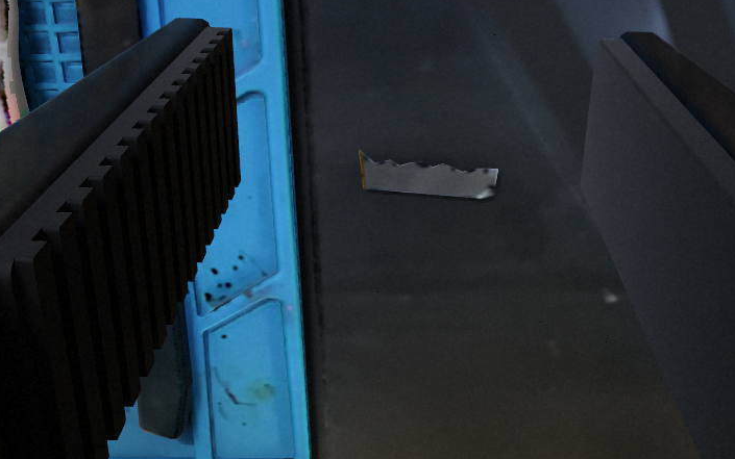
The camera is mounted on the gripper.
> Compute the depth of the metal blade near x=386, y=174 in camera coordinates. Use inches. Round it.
The depth is 10 inches.
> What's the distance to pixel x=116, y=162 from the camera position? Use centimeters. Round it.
It's about 7 centimeters away.
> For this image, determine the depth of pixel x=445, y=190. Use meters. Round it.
Its depth is about 0.26 meters.
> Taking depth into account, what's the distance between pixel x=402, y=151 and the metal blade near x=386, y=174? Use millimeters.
Approximately 8 millimeters.
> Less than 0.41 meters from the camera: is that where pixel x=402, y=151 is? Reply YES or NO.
YES
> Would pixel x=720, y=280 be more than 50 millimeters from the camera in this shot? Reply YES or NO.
YES
